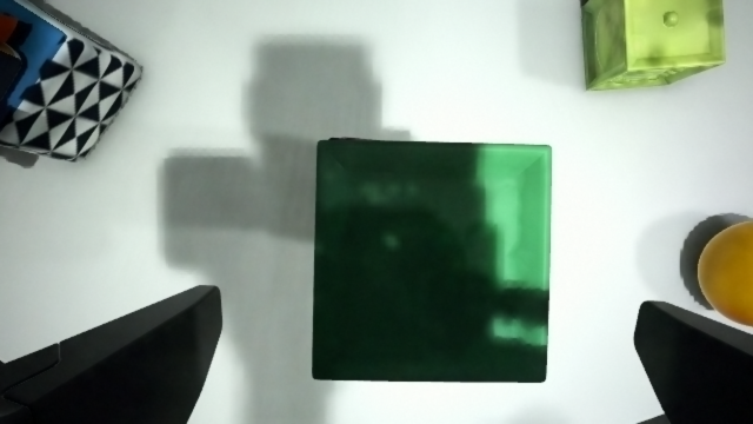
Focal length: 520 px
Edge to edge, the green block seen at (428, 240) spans 2.1 inches.
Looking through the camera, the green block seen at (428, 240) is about 4.6 inches away.
